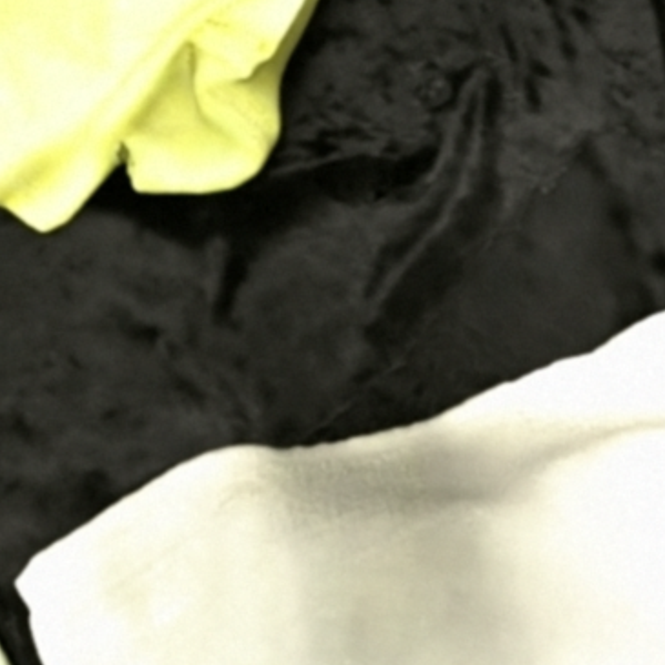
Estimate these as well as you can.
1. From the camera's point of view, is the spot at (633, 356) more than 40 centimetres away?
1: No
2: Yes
1
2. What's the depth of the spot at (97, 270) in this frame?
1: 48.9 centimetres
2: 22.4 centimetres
2
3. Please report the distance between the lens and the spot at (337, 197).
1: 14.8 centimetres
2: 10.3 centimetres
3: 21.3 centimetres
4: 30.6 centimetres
3
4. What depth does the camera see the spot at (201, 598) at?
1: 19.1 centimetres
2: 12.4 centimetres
1
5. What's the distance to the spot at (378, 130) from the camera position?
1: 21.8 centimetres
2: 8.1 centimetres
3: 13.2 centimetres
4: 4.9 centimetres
1
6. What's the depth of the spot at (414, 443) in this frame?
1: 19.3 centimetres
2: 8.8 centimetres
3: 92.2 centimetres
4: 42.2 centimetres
1
